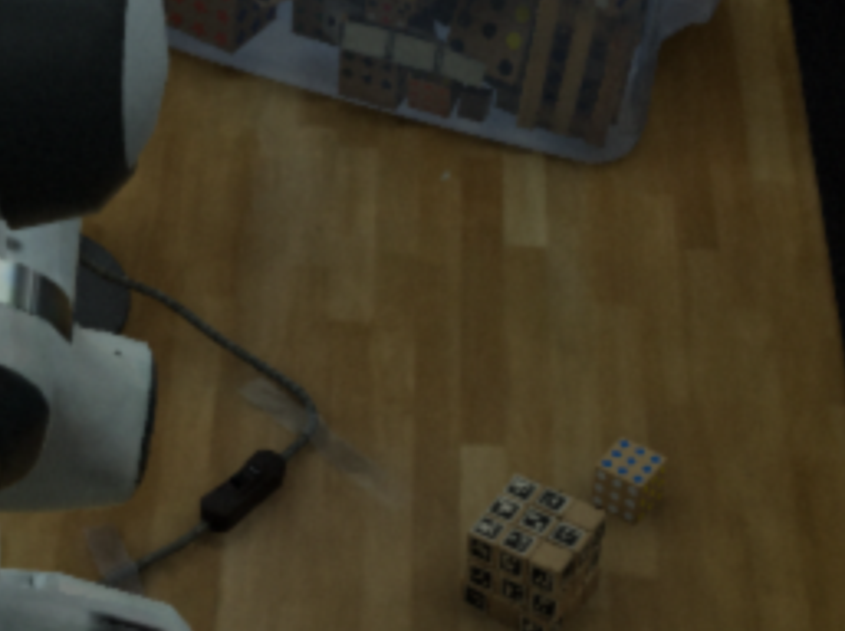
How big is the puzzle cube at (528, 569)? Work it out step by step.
Physical size ~ 7.9 cm
Edges: (501, 624), (566, 493)
Size in pixels = sqrt((566 - 501)**2 + (624 - 493)**2) = 146 px
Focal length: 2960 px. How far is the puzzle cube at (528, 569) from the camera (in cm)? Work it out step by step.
Depth = focal length * physical size / size in pixels = 2960 * 7.9 / 146 = 160.2 cm
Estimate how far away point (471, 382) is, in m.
1.758
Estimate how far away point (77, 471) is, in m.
1.302
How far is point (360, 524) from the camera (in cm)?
166.0
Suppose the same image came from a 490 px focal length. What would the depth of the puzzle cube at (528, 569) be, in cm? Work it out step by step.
Depth = focal length * physical size / size in pixels = 490 * 7.9 / 146 = 26.5 cm
